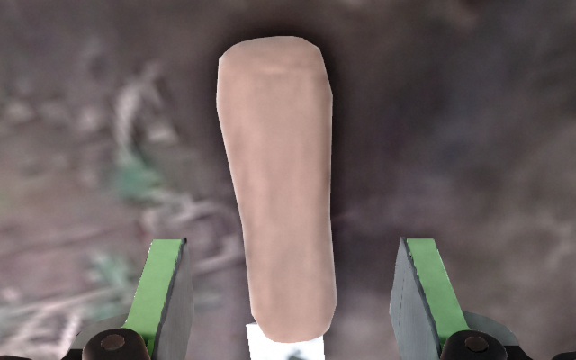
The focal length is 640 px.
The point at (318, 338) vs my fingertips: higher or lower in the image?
lower

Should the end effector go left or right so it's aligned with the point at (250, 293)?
left

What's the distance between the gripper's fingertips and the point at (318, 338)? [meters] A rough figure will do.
0.04 meters

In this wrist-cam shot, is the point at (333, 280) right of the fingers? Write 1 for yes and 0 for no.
1

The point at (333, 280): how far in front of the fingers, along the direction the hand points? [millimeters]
7 millimeters

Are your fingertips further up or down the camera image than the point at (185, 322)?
up

